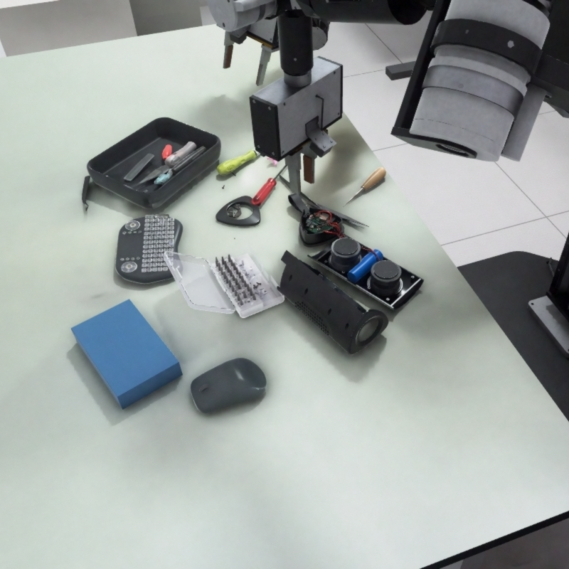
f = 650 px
[INFO] true width of the dark grey mouse seen at x=222, y=392 (centimetres): 5
[INFO] the black curved cover seen at x=311, y=294 measured length (centimetres): 16
[INFO] the dark grey mouse seen at x=222, y=392 span (centimetres): 9
[INFO] nearer of the black triangular ring seen at x=220, y=215 and the dark grey mouse seen at x=222, y=392: dark grey mouse
